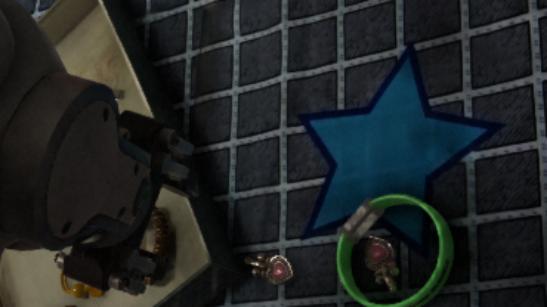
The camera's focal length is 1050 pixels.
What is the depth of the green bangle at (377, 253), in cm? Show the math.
Real size ≈ 7.1 cm
Opposite edges: (337, 253), (453, 253)
Size in the image = 453 - 337 = 116 px
Distance from the camera = focal length · real size / size in the image = 1050 · 7.1 / 116 = 64.3 cm
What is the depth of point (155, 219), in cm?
73.7
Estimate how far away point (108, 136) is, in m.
0.350
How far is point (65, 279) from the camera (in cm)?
79.2
